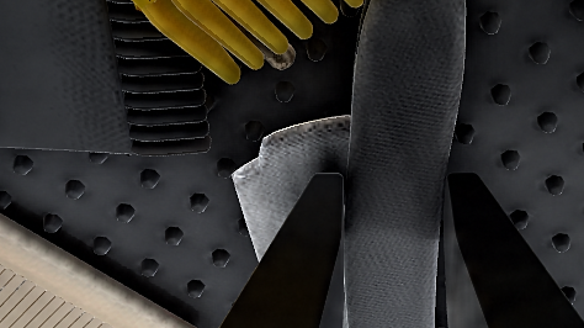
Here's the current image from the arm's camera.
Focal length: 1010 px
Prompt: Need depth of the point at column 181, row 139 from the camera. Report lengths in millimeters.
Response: The camera is 136 millimeters from the point at column 181, row 139.

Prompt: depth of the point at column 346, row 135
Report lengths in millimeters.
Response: About 133 millimeters.

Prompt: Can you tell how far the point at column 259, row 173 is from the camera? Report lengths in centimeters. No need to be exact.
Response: Depth: 14 centimeters.

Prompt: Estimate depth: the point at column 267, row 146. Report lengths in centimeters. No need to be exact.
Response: Around 14 centimeters.

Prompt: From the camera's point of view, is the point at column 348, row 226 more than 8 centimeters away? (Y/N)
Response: Y

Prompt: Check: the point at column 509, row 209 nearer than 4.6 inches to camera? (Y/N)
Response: N

